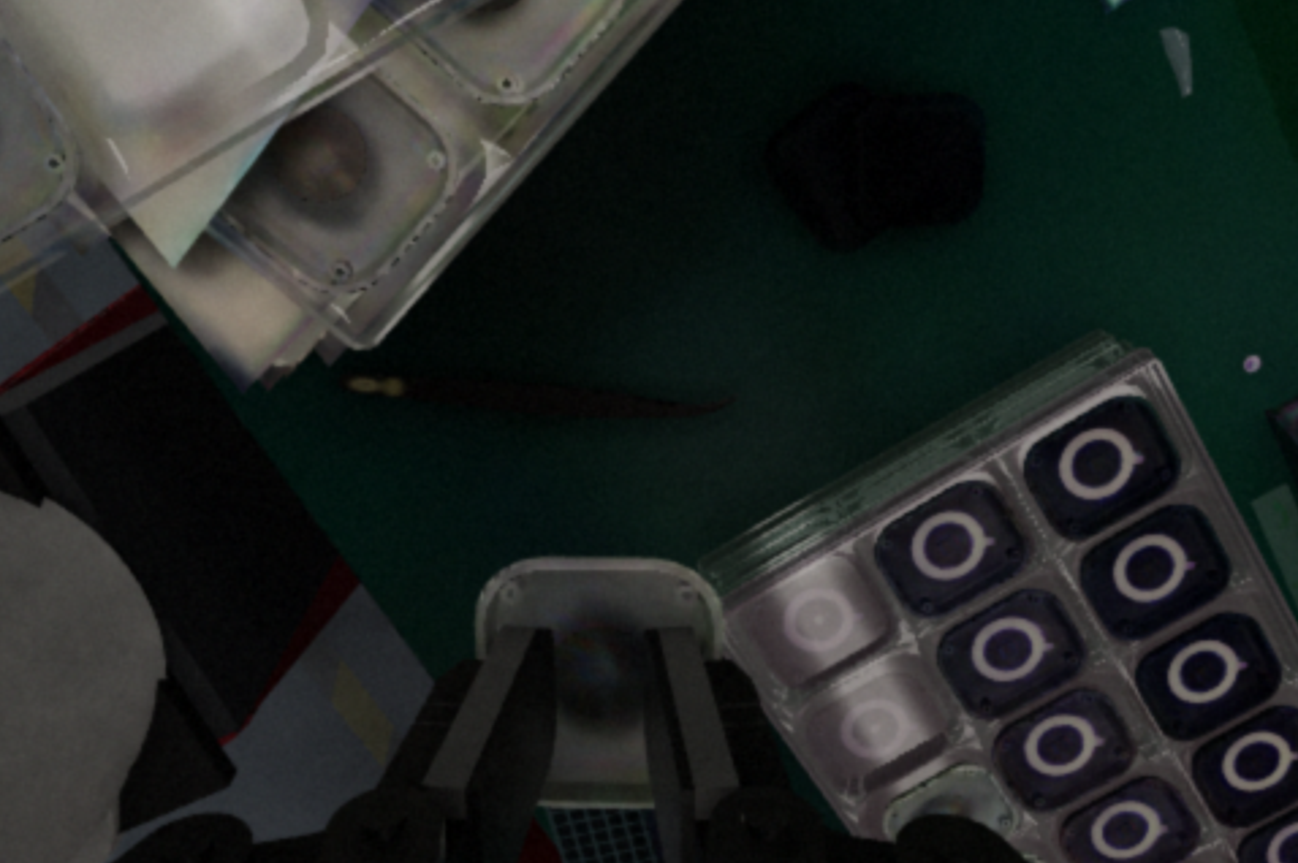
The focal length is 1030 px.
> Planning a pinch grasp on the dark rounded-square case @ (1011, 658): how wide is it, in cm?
Roughly 4.4 centimetres.
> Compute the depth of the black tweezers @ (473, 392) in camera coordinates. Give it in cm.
Roughly 34.6 centimetres.
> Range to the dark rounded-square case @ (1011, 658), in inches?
Roughly 13.3 inches.
